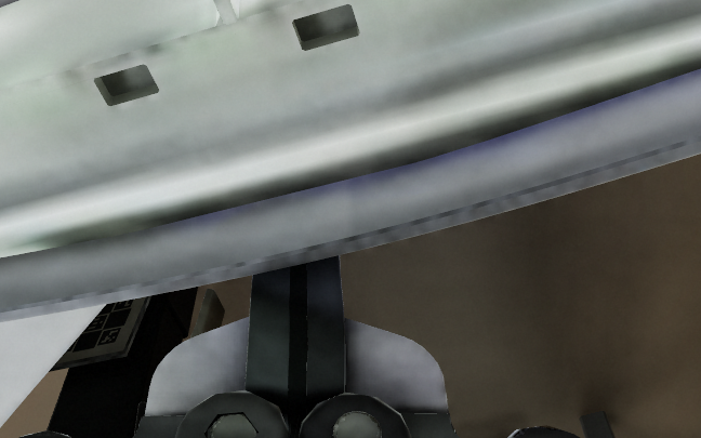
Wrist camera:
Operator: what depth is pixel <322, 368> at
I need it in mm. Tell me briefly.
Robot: Along the camera's viewing axis, pixel <322, 368> is 88 millimetres out.
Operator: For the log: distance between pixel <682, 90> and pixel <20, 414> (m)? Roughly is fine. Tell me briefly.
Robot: The distance separating pixel <682, 90> and pixel <20, 414> is roughly 1.57 metres.
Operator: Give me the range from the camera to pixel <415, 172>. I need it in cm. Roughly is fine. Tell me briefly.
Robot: The distance between the lens and pixel <415, 172> is 10 centimetres.
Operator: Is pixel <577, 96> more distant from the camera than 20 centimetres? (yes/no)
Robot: No.
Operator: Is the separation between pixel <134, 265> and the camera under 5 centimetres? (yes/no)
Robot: No.
